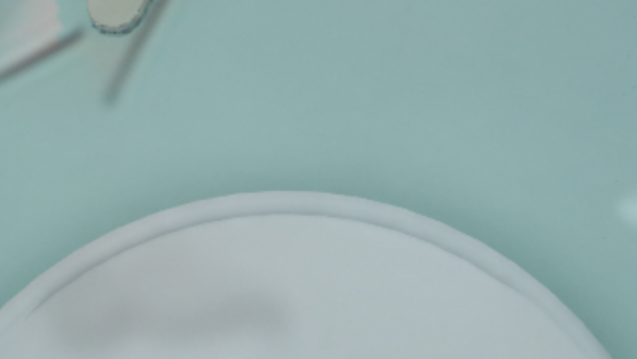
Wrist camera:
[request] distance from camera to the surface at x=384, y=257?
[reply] 123 mm
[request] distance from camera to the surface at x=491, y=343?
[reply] 120 mm
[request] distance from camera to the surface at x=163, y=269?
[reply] 123 mm
